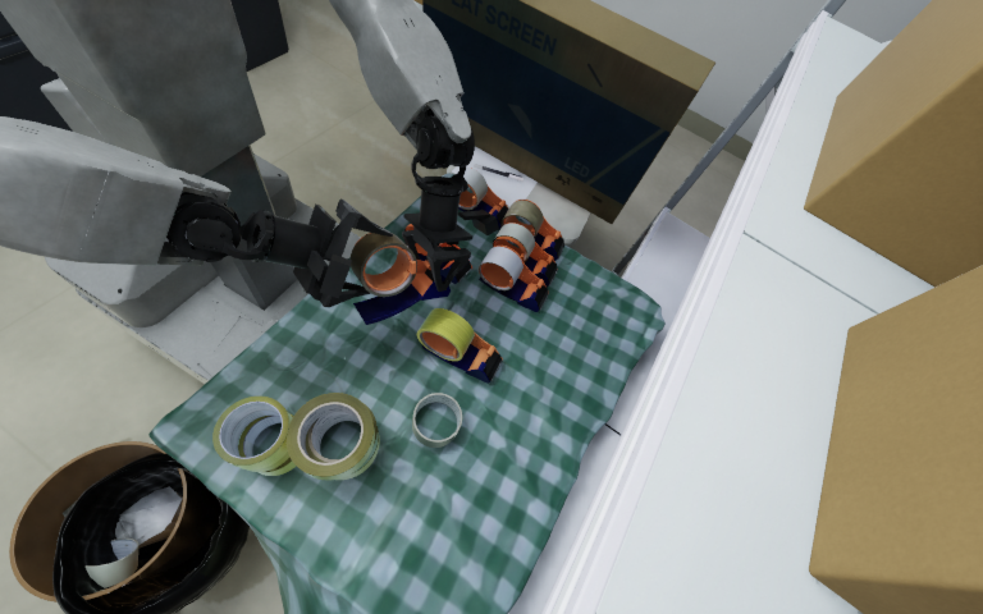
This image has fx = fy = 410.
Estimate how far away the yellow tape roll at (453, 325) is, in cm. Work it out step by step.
Physical size ~ 9.1 cm
Opposite edges: (424, 321), (468, 347)
Size in pixels = sqrt((468 - 424)**2 + (347 - 321)**2) = 51 px
Depth = focal length * physical size / size in pixels = 410 * 9.1 / 51 = 73.2 cm
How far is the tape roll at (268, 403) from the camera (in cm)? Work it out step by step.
Physical size ~ 9.6 cm
Opposite edges: (252, 396), (252, 469)
Size in pixels = 469 - 396 = 73 px
Depth = focal length * physical size / size in pixels = 410 * 9.6 / 73 = 53.9 cm
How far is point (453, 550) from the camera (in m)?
0.633
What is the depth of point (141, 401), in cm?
104.0
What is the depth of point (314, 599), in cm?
59.9
